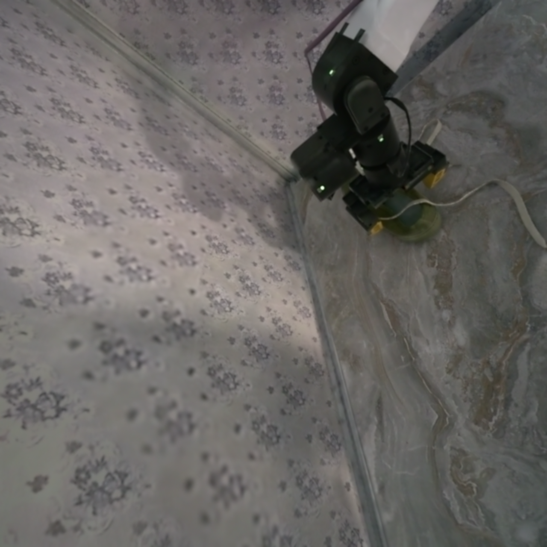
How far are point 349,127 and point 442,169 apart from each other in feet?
0.626

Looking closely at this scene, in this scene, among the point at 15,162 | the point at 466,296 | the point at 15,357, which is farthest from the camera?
the point at 466,296

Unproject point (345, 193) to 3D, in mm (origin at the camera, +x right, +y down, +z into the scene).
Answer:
(141, -157, 695)

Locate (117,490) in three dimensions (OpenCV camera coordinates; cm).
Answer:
(-13.1, 18.2, 29.6)

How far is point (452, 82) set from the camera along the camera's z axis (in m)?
0.647

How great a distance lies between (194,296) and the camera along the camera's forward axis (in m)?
0.483

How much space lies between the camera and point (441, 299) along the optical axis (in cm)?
51.2

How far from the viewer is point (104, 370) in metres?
0.343

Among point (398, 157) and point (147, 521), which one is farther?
point (398, 157)

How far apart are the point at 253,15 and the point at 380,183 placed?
0.458 m

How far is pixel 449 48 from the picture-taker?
68.3 centimetres

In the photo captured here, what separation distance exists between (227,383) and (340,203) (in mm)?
462

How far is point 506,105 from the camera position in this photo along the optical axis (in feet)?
1.809

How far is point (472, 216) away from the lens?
52.3cm

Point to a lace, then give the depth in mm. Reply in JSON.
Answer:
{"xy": [521, 206], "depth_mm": 476}

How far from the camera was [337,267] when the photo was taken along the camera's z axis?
0.684m

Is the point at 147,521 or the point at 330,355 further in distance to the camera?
the point at 330,355

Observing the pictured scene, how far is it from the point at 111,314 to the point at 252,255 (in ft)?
1.011
